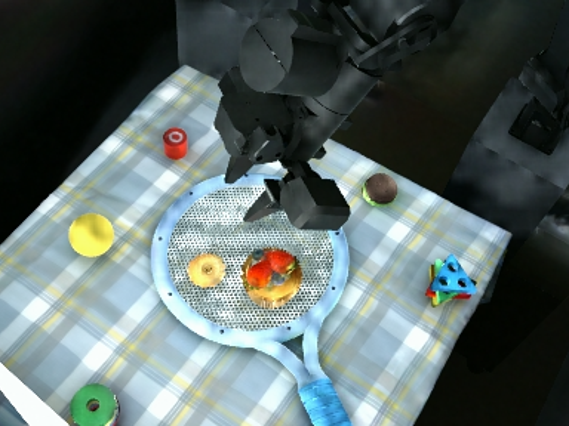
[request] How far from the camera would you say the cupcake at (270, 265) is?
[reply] 780 millimeters.
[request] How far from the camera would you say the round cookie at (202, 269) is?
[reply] 831 millimeters.
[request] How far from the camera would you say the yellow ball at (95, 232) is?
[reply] 813 millimeters.
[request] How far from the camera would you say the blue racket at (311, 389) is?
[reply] 766 millimeters.
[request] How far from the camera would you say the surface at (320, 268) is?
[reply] 853 millimeters.
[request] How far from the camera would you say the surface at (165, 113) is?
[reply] 964 millimeters.
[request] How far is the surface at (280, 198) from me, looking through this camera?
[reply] 651 millimeters.
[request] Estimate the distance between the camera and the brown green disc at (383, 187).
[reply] 917 millimeters.
